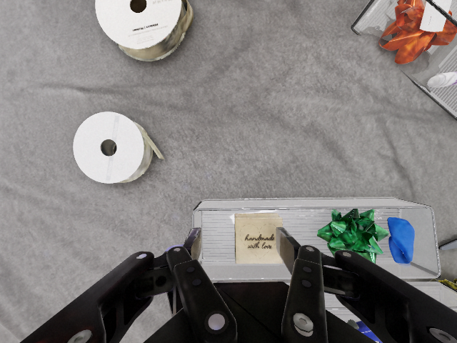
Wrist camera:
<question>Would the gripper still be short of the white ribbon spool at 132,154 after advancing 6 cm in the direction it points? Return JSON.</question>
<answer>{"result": false}</answer>
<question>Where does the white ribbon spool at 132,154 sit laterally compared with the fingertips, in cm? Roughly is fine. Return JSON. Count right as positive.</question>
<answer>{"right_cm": -12}</answer>
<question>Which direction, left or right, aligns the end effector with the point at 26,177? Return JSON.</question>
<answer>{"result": "left"}</answer>
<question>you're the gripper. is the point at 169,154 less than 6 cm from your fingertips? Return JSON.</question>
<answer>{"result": false}</answer>
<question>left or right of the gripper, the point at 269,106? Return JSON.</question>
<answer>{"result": "right"}</answer>
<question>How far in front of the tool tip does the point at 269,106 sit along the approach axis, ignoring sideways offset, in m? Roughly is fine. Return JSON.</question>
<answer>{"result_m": 0.04}</answer>
